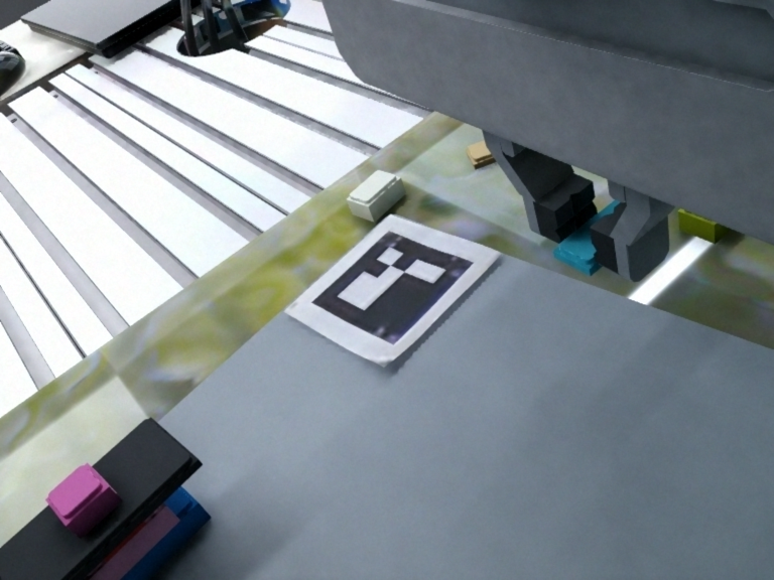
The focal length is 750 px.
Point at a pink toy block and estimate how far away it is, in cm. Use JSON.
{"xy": [70, 500], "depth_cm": 22.3}
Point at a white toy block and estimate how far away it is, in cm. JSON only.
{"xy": [379, 197], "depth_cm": 35.4}
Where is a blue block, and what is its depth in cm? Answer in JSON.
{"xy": [184, 503], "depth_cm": 25.1}
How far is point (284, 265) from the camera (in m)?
0.35
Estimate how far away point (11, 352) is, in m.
0.37
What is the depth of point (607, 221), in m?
0.23
